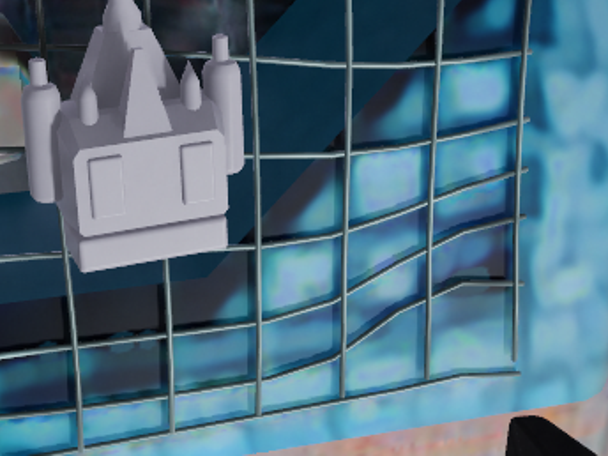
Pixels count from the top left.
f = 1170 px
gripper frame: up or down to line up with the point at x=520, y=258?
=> down
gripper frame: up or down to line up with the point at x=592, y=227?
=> down
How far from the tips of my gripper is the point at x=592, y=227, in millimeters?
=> 137 mm
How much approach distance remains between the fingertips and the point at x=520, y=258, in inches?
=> 4.0 in
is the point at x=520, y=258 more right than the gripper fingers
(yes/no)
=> yes
